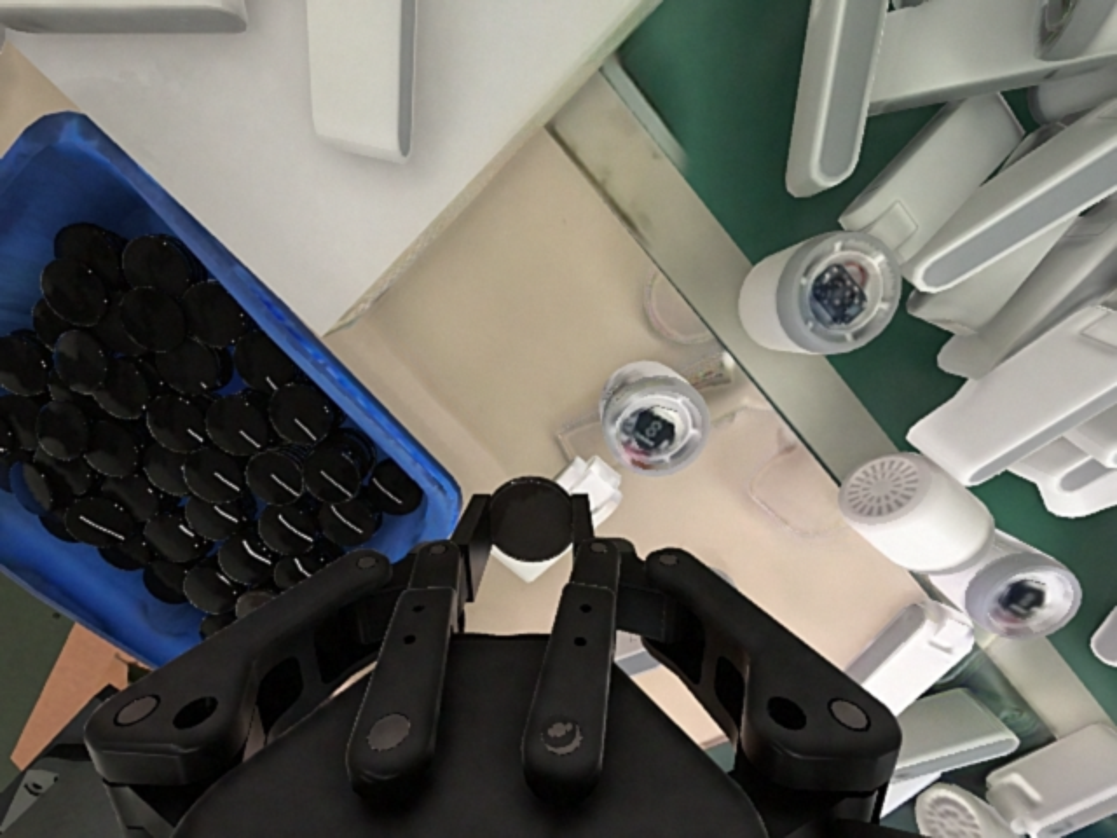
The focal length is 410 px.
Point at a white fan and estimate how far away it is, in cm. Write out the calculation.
Location: (362, 60)
Edge pixels: (310, 82), (414, 82)
Apparent size = 414 − 310 = 104 px
Actual size ≈ 4.3 cm
Depth = focal length × actual size / apparent size = 410 × 4.3 / 104 = 17.0 cm
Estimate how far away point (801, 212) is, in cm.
24.4
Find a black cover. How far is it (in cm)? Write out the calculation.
Location: (154, 267)
Edge pixels: (151, 287), (166, 241)
Apparent size = √((166 − 151)² + (287 − 241)²) = 48 px
Actual size ≈ 2.8 cm
Depth = focal length × actual size / apparent size = 410 × 2.8 / 48 = 23.9 cm
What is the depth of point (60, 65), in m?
0.193
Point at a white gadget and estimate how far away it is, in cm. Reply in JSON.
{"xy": [993, 433], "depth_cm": 21.2}
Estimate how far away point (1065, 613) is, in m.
0.253
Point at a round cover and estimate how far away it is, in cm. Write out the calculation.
Location: (538, 515)
Edge pixels: (490, 521), (570, 516)
Apparent size = √((570 − 490)² + (521 − 516)²) = 80 px
Actual size ≈ 3.1 cm
Depth = focal length × actual size / apparent size = 410 × 3.1 / 80 = 15.9 cm
